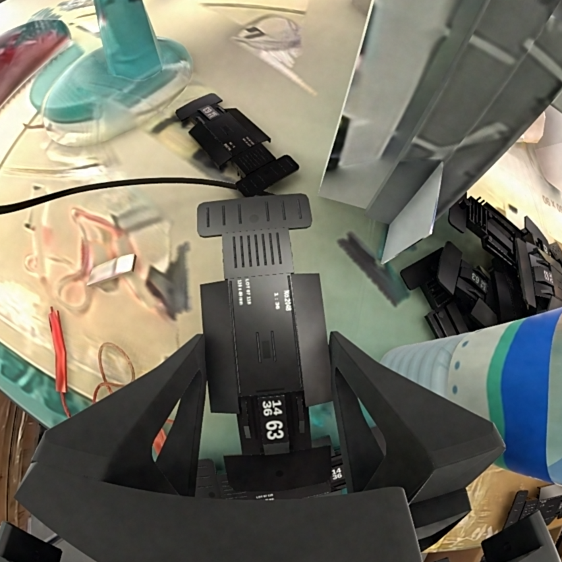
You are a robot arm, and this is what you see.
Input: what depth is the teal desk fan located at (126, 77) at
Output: I'd estimate 214 mm.
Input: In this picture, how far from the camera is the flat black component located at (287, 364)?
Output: Roughly 109 mm from the viewpoint.
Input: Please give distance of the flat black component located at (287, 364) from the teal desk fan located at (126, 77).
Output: It comes to 292 mm.
